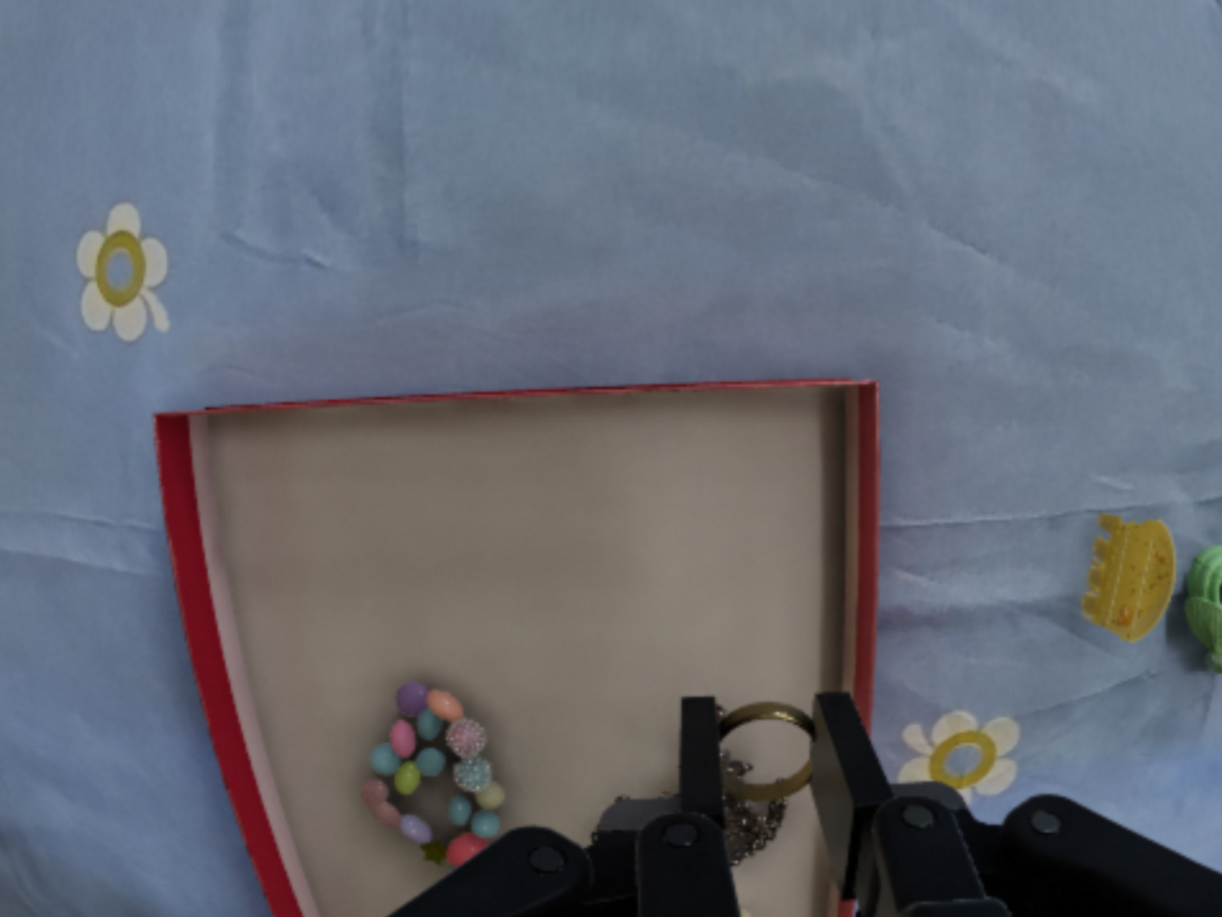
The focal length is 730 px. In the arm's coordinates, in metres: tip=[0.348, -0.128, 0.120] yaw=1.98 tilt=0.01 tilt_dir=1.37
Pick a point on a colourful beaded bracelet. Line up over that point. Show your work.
Colourful beaded bracelet: pixel (472, 779)
Spot straight below the gripper: (734, 589)
Offset right in the image ≈ -0.083 m
Offset up in the image ≈ -0.061 m
Image right, in the arm's axes = (cos(yaw), sin(yaw)) = (cos(1.98), sin(1.98)) = (-0.398, 0.917)
Image up, in the arm's axes = (-sin(yaw), cos(yaw)) = (-0.917, -0.398)
Move = offset right * image right + offset up * image up = -0.083 * (-0.398, 0.917) + (-0.061) * (-0.917, -0.398) = (0.089, -0.052) m
New position = tip + move = (0.348, -0.128) + (0.089, -0.052) = (0.437, -0.180) m
Distance to move = sqrt(0.089^2 + (-0.052)^2) = 0.103 m
Lined up to begin with (within 0.02 m)? 0.103 >= 0.02, so no
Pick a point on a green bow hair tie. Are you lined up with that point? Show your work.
Green bow hair tie: pixel (1220, 621)
Spot straight below the gripper: (734, 589)
Offset right in the image ≈ 0.170 m
Offset up in the image ≈ -0.016 m
Image right, in the arm's axes = (cos(yaw), sin(yaw)) = (cos(1.98), sin(1.98)) = (-0.398, 0.917)
Image up, in the arm's axes = (-sin(yaw), cos(yaw)) = (-0.917, -0.398)
Move = offset right * image right + offset up * image up = 0.170 * (-0.398, 0.917) + (-0.016) * (-0.917, -0.398) = (-0.053, 0.162) m
New position = tip + move = (0.348, -0.128) + (-0.053, 0.162) = (0.295, 0.034) m
Distance to move = sqrt((-0.053)^2 + 0.162^2) = 0.170 m
Lined up (within 0.02 m)? 0.170 >= 0.02, so no
